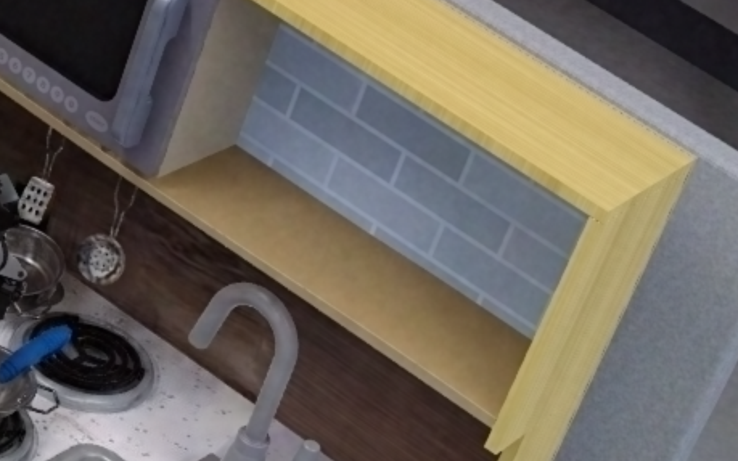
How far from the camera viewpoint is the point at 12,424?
2067 millimetres

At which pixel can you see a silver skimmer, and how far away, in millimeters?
(94, 246), 2197 millimeters

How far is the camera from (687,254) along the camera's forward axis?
2.034 metres

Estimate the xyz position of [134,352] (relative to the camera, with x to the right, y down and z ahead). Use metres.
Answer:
(-0.213, 0.111, 2.195)

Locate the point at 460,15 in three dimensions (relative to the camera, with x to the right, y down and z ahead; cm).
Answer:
(7.6, -17.8, 198.3)

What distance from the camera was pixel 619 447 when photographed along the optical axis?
2.124 metres

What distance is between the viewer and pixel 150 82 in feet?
6.441

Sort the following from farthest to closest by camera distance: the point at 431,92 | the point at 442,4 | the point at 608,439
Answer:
the point at 608,439 → the point at 442,4 → the point at 431,92

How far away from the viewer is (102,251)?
219.5 centimetres

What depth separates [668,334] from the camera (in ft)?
6.778

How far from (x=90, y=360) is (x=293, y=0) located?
17.73 inches

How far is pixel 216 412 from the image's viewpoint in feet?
7.196

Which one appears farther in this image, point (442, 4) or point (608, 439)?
point (608, 439)

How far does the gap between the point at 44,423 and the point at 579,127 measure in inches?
21.76

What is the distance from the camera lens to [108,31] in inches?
78.77

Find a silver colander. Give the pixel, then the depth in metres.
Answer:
(4, 399), 2.053 metres

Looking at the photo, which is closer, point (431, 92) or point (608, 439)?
point (431, 92)

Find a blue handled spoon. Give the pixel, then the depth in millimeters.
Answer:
[21,360], 2047 millimeters

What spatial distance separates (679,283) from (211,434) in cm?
44.4

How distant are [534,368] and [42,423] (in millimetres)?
478

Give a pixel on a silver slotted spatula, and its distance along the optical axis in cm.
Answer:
(23,212), 223.6 cm

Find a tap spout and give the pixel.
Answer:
(261, 429)
